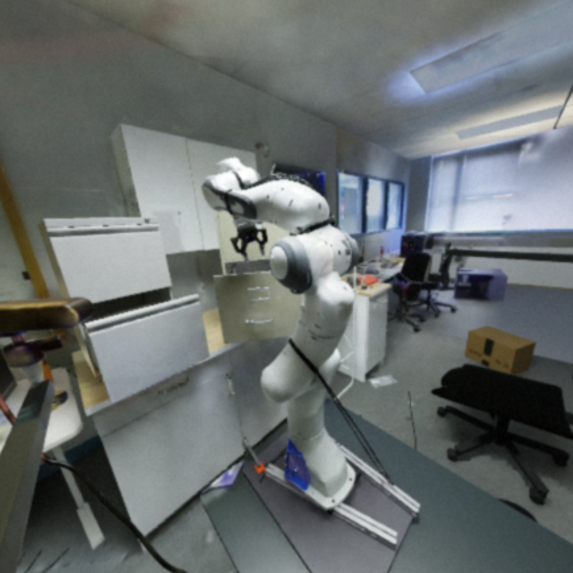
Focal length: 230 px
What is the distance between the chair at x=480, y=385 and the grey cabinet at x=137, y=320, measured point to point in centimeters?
about 192.2 cm
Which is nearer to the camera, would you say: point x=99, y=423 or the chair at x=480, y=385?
point x=99, y=423
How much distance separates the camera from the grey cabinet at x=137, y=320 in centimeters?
about 85.3 cm
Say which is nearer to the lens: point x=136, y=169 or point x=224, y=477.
point x=224, y=477
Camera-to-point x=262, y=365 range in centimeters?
about 150.8 cm
